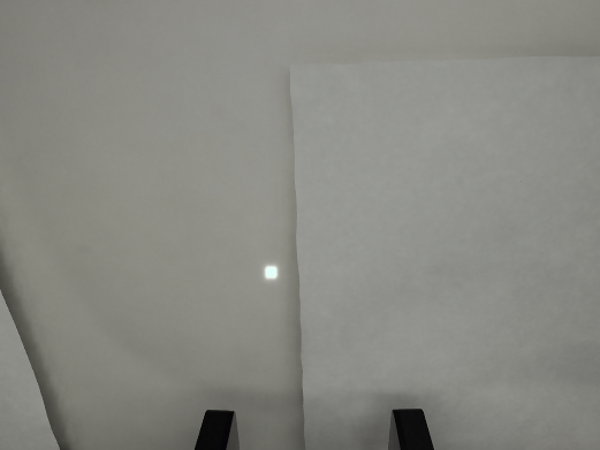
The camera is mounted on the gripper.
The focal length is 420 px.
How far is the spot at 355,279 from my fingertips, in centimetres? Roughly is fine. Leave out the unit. 4
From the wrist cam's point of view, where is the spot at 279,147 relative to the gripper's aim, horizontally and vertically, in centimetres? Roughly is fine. 1 to the left / 7 up
